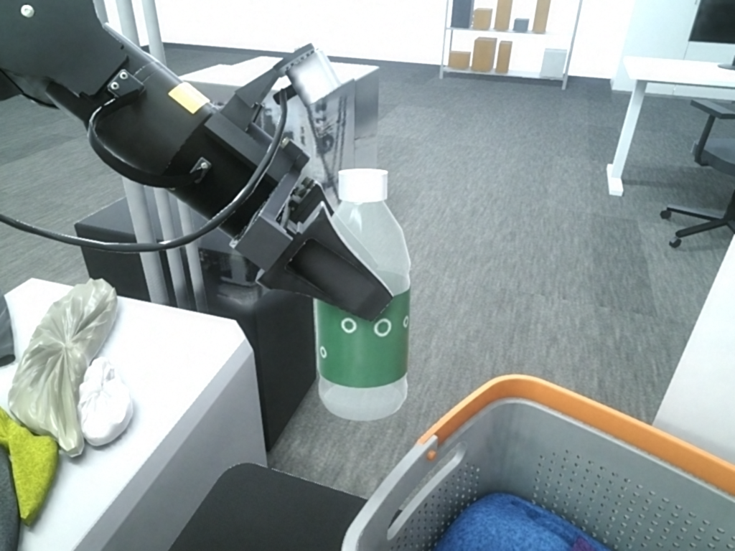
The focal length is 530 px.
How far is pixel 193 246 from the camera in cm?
116.9

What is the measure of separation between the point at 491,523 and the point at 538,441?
0.088m

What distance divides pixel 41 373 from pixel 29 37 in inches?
34.59

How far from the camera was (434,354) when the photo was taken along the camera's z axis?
196.5 cm

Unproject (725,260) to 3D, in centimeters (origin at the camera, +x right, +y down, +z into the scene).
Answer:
(27.1, -1.1, 39.9)

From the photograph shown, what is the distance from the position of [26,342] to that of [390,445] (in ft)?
3.281

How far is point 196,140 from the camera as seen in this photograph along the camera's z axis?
284 mm

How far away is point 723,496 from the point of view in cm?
40.9

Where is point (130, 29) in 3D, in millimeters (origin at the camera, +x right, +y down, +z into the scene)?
(-429, -445, 952)

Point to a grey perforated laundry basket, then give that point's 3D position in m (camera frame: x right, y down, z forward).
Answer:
(487, 422), at (0.113, 0.138, 0.493)

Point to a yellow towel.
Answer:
[27,449]

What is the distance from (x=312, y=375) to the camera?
70.38 inches

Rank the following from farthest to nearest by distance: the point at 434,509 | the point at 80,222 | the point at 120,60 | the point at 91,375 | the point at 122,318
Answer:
the point at 80,222 → the point at 122,318 → the point at 91,375 → the point at 434,509 → the point at 120,60

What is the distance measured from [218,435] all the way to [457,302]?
139.4 centimetres

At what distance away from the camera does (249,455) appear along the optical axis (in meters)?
1.234

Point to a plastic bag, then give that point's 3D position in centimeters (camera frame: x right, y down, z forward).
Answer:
(72, 326), at (-60.2, 10.5, 107.6)

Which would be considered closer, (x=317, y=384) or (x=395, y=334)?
(x=395, y=334)

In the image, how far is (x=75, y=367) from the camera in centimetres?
96.7

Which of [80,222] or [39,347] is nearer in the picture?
[39,347]

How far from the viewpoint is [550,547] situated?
0.454 m
